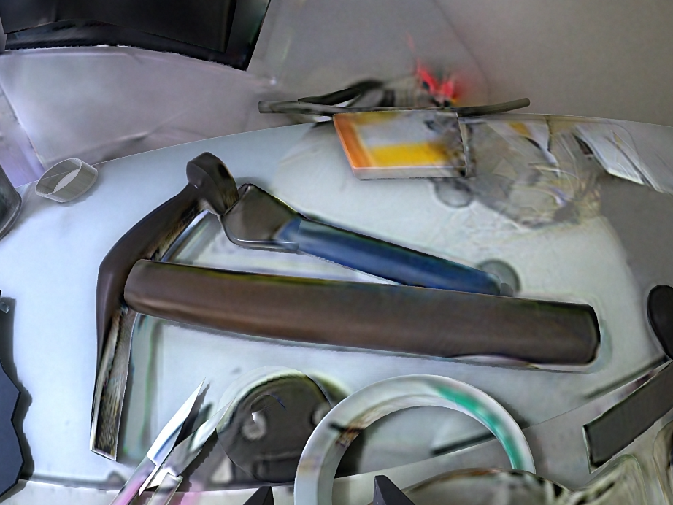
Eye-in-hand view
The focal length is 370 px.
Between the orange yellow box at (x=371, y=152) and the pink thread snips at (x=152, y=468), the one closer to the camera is the pink thread snips.
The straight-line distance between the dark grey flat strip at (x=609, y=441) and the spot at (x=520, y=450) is 51 millimetres.
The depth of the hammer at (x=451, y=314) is 141 millimetres.
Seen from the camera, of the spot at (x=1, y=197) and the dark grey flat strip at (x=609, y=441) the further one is the spot at (x=1, y=197).
